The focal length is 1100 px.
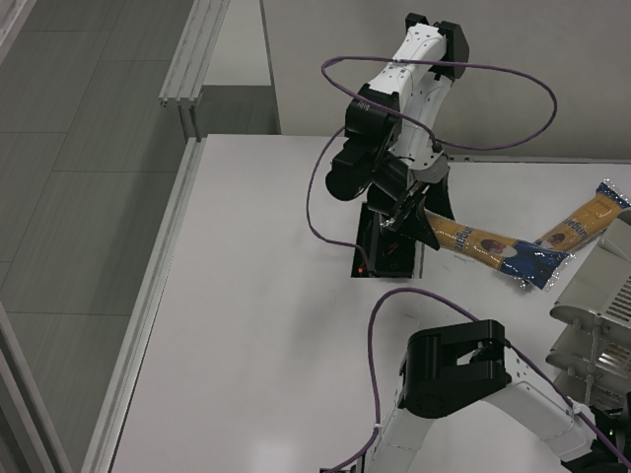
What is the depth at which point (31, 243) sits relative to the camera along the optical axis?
10.693 ft

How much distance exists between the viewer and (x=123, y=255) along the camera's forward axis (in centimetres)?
318.8

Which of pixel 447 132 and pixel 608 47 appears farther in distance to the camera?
pixel 447 132

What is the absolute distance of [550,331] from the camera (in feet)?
6.106

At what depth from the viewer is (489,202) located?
2104 mm

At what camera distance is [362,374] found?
1.823 m

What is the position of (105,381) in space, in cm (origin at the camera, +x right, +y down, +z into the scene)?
(-54.5, 37.8, 285.3)

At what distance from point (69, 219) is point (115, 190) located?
0.568 ft

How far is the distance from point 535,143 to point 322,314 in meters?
0.613

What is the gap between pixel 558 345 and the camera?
5.497 ft

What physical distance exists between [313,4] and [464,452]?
2.900ft

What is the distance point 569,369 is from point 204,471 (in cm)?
58.3

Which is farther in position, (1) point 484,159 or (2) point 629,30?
(1) point 484,159

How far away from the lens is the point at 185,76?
250.7cm

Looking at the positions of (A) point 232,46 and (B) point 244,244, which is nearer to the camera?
(B) point 244,244

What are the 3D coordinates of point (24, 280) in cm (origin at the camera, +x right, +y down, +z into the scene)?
(-83.6, 12.6, 315.1)

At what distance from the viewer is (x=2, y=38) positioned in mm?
872
